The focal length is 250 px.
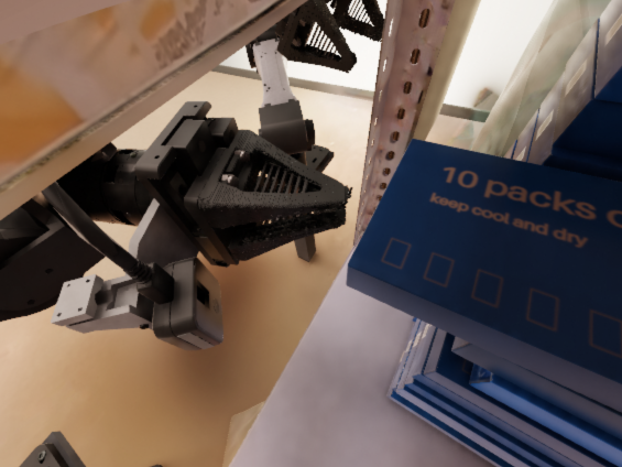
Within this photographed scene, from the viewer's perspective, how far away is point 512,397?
13.5cm

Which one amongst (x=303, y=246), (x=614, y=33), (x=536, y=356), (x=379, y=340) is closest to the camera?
(x=536, y=356)

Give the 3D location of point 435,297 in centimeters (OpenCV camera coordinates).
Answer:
(5.2, 2.7, 10.8)

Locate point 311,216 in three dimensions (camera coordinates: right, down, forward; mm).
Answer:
(-1, -11, 166)

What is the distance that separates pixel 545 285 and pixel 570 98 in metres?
0.120

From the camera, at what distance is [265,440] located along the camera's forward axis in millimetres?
289

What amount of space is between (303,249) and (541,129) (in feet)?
1.879

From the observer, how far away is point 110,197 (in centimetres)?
15.5

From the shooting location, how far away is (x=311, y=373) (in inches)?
12.79

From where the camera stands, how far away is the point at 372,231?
129 mm

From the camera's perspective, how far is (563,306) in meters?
0.103

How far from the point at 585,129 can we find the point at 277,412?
0.368 m

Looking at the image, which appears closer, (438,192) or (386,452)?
(438,192)

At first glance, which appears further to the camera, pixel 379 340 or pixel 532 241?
pixel 379 340

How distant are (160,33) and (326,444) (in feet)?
1.219

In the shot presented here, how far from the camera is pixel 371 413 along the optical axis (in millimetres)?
299

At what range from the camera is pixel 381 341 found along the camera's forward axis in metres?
0.342
